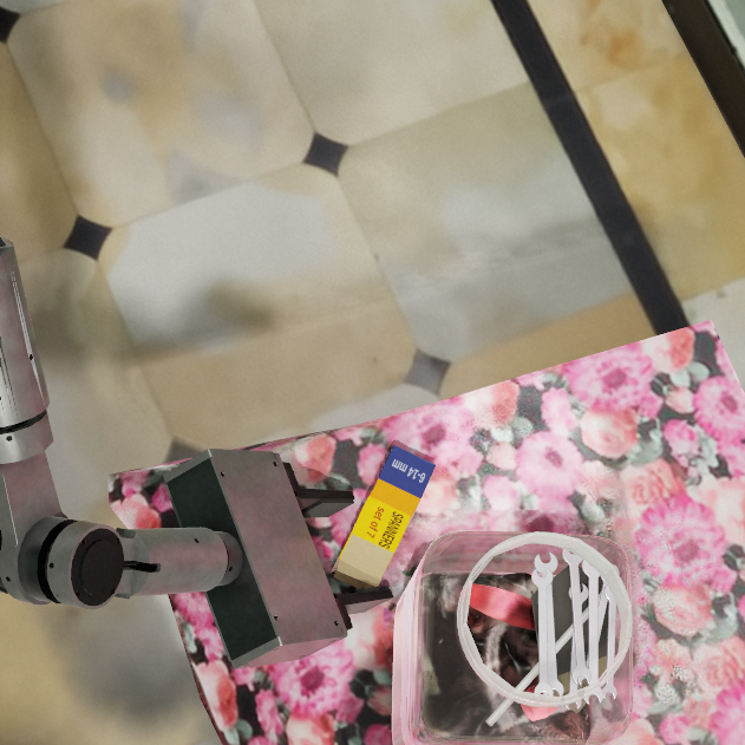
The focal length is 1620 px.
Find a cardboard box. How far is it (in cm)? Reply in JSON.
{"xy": [377, 548], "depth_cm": 122.6}
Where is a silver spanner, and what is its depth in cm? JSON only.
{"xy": [594, 622], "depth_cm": 107.2}
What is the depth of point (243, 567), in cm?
107.1
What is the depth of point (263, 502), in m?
1.11
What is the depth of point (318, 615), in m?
1.11
